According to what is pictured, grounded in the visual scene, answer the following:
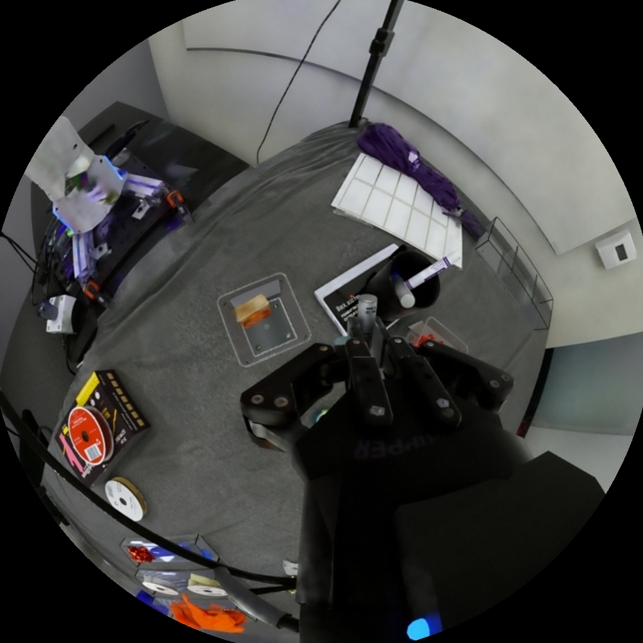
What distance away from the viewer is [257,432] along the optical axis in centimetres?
8.4

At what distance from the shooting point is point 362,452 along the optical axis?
6.3 centimetres

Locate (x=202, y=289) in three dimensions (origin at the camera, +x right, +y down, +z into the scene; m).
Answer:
(-0.203, -0.055, 0.352)

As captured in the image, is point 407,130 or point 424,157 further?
point 424,157

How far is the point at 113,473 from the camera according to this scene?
25.4 centimetres

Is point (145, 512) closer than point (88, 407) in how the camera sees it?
No

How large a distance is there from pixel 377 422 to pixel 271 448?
50mm

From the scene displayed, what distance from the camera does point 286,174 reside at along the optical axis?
41.4 centimetres

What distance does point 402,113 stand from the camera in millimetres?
428

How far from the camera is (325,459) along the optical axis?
61 millimetres

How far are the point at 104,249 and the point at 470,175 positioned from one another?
91.8cm

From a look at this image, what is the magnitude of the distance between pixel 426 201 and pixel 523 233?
33.3 centimetres

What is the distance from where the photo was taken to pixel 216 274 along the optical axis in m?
0.361

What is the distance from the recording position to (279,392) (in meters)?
0.088

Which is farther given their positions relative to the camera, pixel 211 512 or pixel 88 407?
pixel 211 512

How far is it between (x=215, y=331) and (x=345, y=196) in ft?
1.193

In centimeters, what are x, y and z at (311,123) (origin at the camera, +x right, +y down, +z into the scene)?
(-3.7, -74.6, 63.7)

